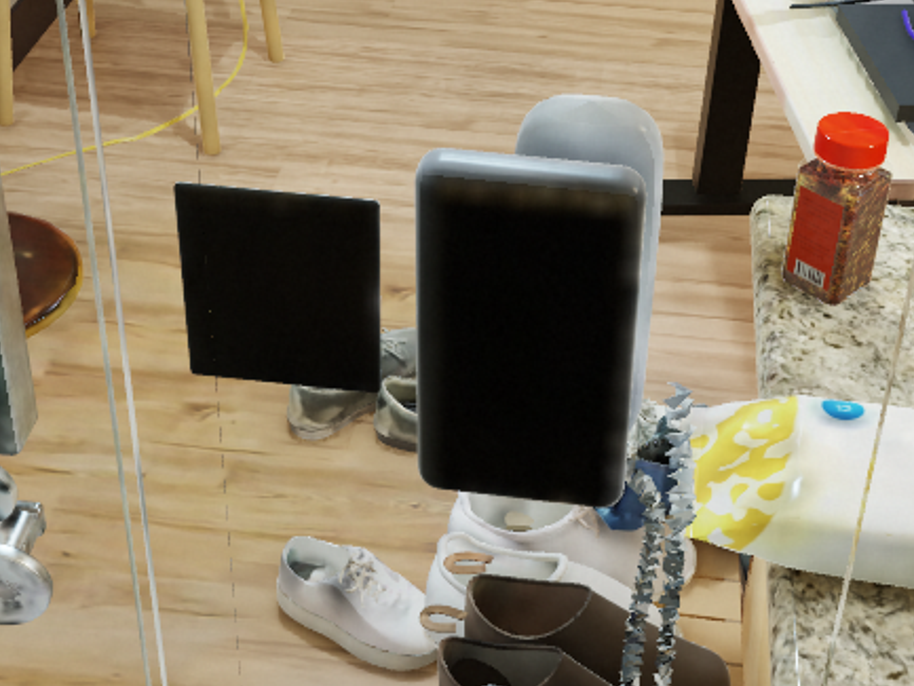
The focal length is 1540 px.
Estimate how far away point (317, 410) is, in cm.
232.0
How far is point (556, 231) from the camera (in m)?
0.683
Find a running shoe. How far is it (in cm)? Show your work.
Pixel: (353, 585)
Edge pixels: (336, 643), (383, 564)
Apparent span = sqrt((383 - 336)**2 + (643 - 564)**2) = 92 px
Actual span ~ 11.8 cm
Distance = focal length * actual span / apparent span = 1540 * 11.8 / 92 = 197.5 cm
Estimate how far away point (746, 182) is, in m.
2.834
